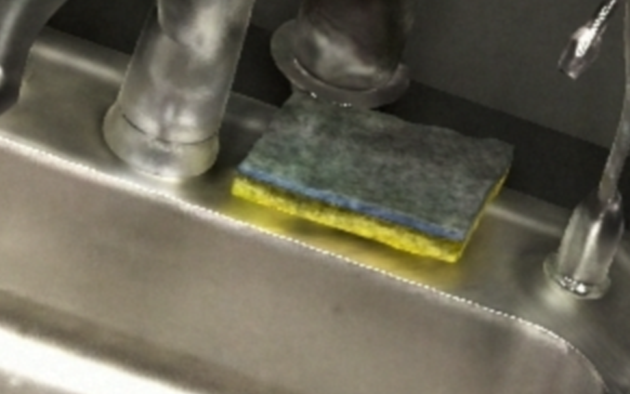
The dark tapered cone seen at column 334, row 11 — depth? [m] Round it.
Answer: 2.0 m
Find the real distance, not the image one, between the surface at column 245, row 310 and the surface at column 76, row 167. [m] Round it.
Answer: 0.1 m
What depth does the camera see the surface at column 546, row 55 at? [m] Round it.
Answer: 2.1 m
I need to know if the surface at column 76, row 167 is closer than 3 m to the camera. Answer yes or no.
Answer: yes
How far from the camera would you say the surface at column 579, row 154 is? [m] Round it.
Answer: 2.1 m
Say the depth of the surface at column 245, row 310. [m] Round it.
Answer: 2.0 m
